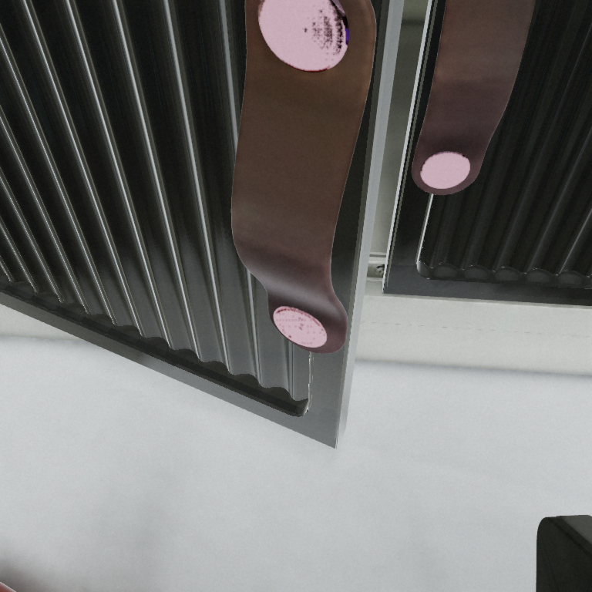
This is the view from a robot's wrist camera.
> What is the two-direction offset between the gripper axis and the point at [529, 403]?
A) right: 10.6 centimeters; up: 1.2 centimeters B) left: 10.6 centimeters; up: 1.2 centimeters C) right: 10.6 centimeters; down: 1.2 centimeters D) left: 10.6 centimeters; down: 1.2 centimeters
C) right: 10.6 centimeters; down: 1.2 centimeters
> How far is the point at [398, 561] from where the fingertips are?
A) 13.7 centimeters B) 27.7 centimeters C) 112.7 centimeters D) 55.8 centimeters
A) 13.7 centimeters
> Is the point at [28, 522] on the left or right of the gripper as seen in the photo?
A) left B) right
A) left
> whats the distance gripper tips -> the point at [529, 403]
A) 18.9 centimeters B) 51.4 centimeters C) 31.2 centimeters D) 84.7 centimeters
A) 18.9 centimeters
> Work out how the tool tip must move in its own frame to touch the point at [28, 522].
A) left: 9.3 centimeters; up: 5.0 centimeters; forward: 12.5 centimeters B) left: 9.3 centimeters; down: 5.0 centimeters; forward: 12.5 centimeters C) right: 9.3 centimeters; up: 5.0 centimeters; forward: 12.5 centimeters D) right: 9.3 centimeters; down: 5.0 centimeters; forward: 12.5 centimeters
B) left: 9.3 centimeters; down: 5.0 centimeters; forward: 12.5 centimeters
